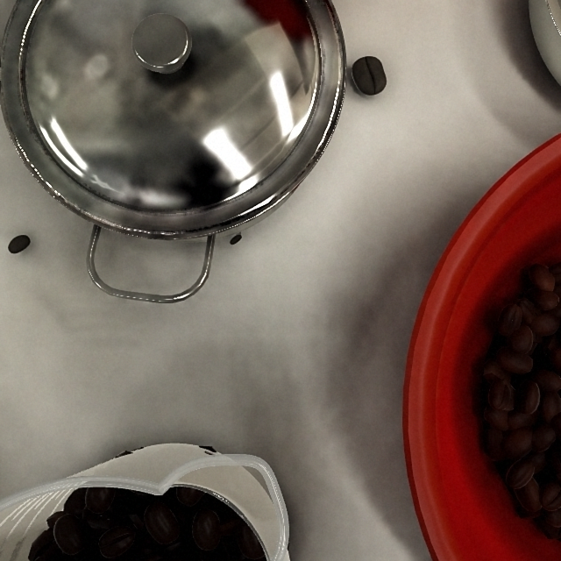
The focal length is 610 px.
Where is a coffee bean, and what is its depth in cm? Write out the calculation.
Position in the image: (370, 85)
Endpoints: (362, 57), (375, 94)
Size in the image = √((375 − 362)² + (94 − 57)²) = 39 px
Real size ≈ 1.3 cm
Depth = focal length × real size ÷ size in the image = 610 × 1.3 ÷ 39 = 20.3 cm
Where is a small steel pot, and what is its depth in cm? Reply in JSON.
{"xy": [238, 224], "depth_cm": 16.7}
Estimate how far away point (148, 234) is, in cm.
16.7
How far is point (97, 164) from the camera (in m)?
0.17
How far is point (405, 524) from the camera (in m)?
0.20
